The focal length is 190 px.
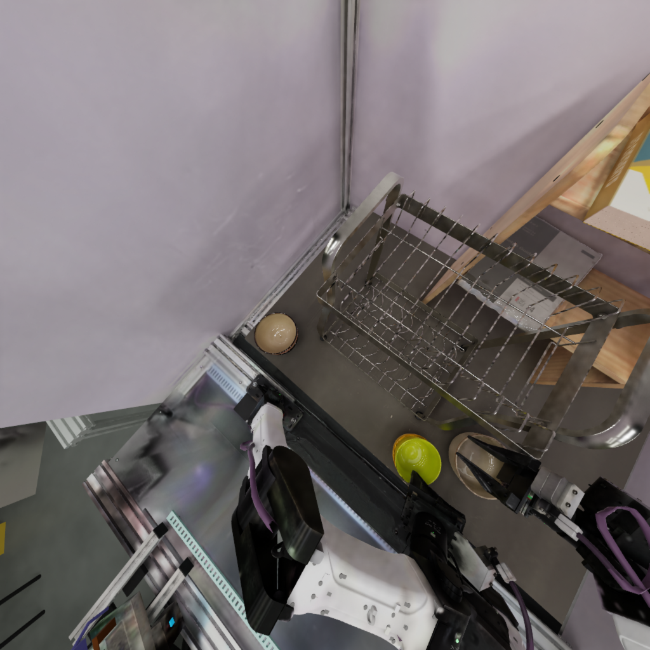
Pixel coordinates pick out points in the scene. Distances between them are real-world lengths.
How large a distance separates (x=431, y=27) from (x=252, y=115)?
36.8 cm

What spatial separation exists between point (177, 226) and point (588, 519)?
2.908ft

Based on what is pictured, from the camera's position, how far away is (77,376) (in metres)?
0.403

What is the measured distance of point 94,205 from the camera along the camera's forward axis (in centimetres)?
28.2

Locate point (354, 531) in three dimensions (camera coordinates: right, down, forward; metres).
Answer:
(0.081, 0.565, 0.526)

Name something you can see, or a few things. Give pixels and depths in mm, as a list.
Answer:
- wooden shelf (557, 190): 252 mm
- green bowl (413, 452): 530 mm
- silver dish rack (570, 381): 263 mm
- dark-rimmed bowl (272, 327): 636 mm

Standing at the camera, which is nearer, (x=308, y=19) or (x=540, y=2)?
(x=540, y=2)

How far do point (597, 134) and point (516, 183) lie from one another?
0.769 feet

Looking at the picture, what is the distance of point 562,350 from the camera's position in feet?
1.833

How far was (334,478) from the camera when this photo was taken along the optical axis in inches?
21.98

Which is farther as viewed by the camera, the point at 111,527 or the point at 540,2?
the point at 111,527

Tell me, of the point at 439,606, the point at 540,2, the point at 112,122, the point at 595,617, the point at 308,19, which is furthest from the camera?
the point at 595,617

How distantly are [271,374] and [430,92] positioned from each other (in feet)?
2.732

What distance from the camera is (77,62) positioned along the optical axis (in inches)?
8.31

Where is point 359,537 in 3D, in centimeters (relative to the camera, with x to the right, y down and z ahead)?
(9.4, 57.7, 52.2)

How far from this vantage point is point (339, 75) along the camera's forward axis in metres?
0.466

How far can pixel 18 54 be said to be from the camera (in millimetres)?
187

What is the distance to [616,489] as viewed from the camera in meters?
0.299
